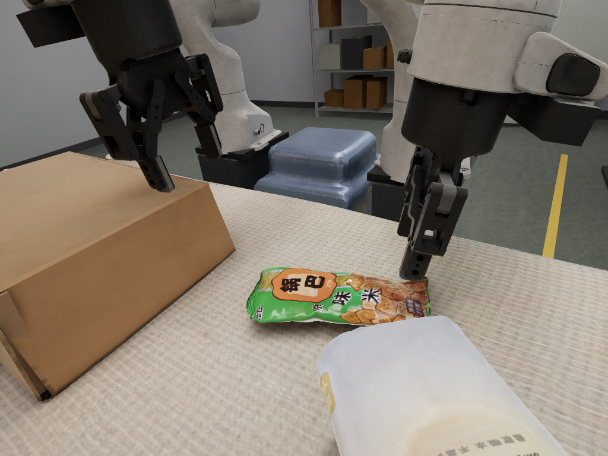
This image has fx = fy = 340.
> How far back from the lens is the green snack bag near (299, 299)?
~36.2 centimetres.
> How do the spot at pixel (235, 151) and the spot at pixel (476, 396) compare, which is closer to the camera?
The spot at pixel (476, 396).
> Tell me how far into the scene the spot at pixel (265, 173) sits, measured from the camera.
~96.2 centimetres.
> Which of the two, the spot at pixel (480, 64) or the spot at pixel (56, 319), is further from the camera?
The spot at pixel (56, 319).
